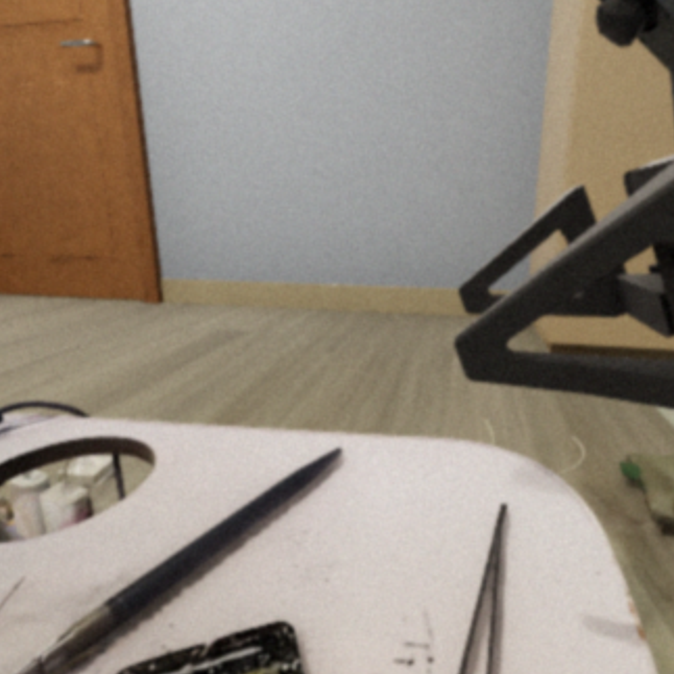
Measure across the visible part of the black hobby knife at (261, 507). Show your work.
True size ≈ 10.9 cm
Edges: (123, 606), (342, 450)
Size in the image = √((342 - 123)² + (606 - 450)²) = 269 px
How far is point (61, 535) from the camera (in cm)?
17.9
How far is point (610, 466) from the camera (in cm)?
68.2
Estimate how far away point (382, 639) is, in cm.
13.6
